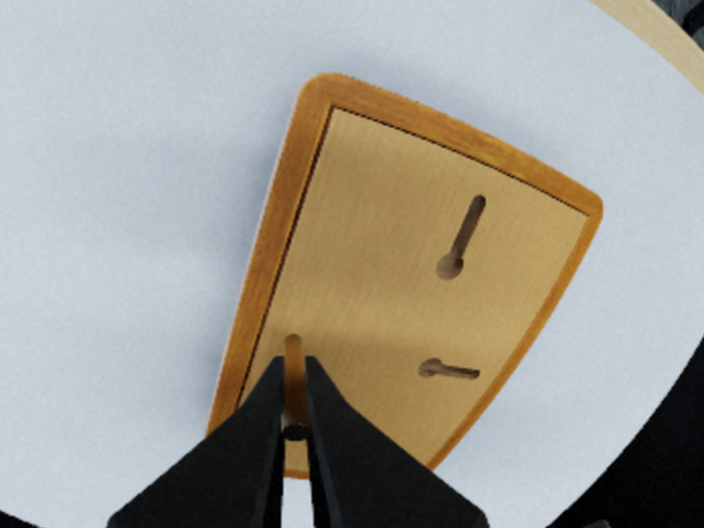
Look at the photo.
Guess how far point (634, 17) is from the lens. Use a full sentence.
Point (634, 17) sits 14.3 cm from the camera.
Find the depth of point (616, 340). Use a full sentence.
The depth at point (616, 340) is 20.7 cm.
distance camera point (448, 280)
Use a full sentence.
The estimated depth of point (448, 280) from the camera is 12.7 cm.
